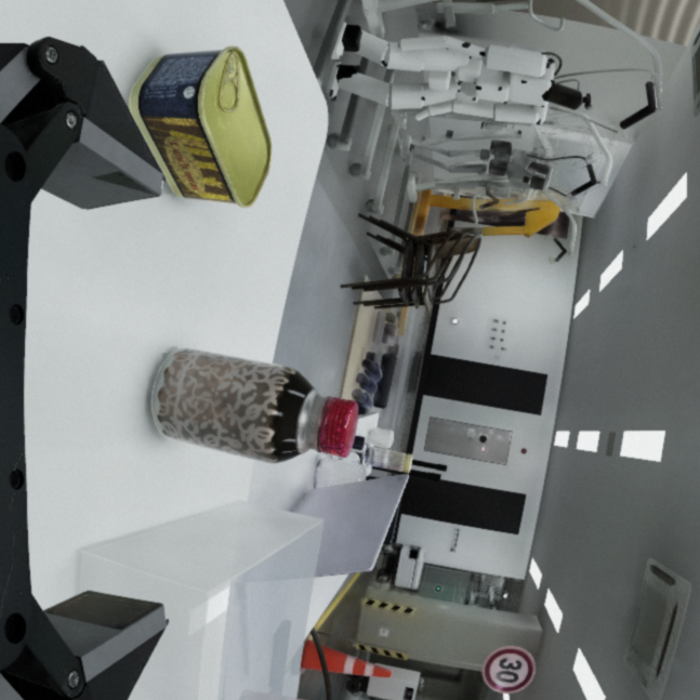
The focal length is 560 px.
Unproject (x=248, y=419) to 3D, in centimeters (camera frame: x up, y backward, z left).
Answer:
(-4.2, -34.1, 6.3)

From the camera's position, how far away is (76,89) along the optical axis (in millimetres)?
103

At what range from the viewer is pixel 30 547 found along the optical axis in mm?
255

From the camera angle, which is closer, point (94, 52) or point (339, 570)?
point (94, 52)

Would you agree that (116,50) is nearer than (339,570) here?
Yes

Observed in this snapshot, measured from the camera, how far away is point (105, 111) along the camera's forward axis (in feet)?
0.374

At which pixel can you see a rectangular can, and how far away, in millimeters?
(198,117), 270 millimeters

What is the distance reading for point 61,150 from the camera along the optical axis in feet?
0.331

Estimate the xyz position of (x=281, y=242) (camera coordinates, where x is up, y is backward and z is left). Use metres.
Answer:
(0.107, -0.553, 0.069)

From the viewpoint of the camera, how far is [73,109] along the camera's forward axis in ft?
0.338

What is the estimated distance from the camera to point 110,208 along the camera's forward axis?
289mm

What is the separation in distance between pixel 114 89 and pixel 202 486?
1.297ft

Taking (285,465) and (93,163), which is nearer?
(93,163)

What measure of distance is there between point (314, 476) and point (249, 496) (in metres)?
0.388

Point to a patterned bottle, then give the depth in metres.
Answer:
(220, 418), 0.346 metres

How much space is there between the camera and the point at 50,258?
250mm

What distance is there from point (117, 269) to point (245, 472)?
30.3cm

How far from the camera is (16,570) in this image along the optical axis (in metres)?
0.069
